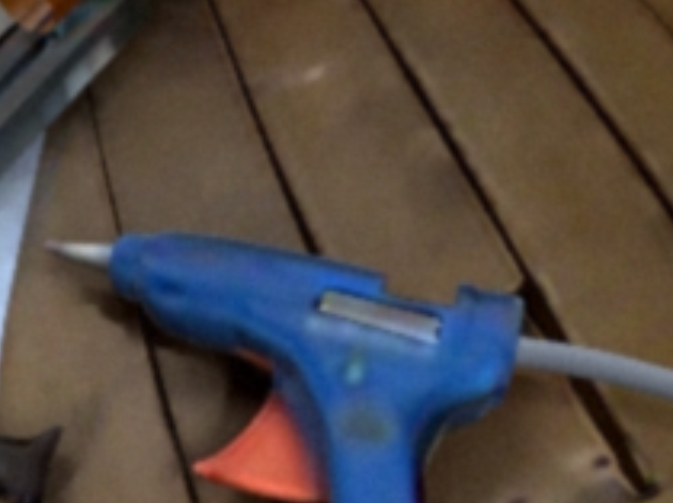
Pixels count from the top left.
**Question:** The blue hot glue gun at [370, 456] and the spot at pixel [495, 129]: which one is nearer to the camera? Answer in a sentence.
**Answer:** Pretty sure it's the blue hot glue gun at [370, 456].

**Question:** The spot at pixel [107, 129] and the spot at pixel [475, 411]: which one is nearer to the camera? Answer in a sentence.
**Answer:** Pretty sure it's the spot at pixel [475, 411].

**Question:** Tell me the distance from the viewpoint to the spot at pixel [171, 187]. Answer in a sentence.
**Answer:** The depth is 24.2 cm.

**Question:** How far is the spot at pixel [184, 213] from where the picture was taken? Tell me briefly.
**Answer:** 23.6 cm.

